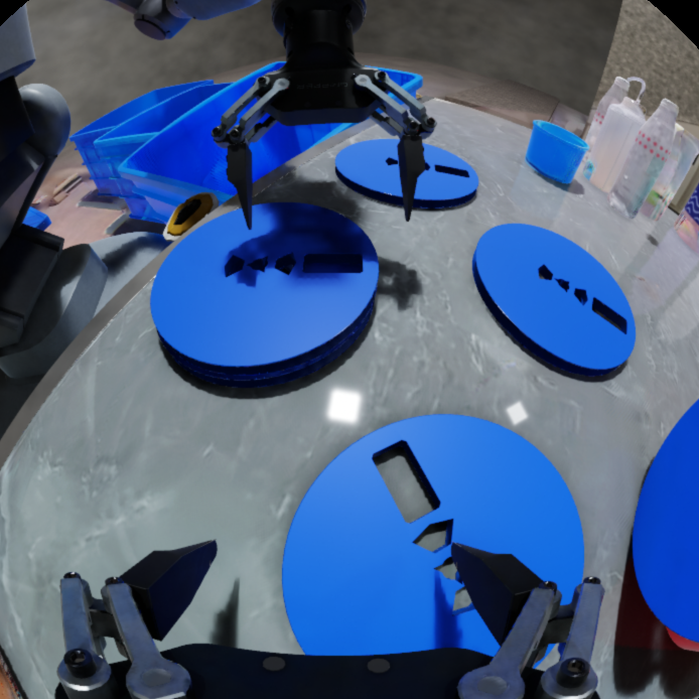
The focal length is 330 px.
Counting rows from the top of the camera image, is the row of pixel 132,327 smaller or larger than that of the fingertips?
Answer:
Smaller
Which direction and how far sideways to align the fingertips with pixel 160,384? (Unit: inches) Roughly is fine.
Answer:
Left: 5 inches
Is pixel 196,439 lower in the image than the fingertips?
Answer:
No
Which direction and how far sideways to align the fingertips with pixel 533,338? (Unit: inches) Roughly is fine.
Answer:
Right: 6 inches
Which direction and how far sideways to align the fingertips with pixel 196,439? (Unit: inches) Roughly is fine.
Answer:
Left: 3 inches
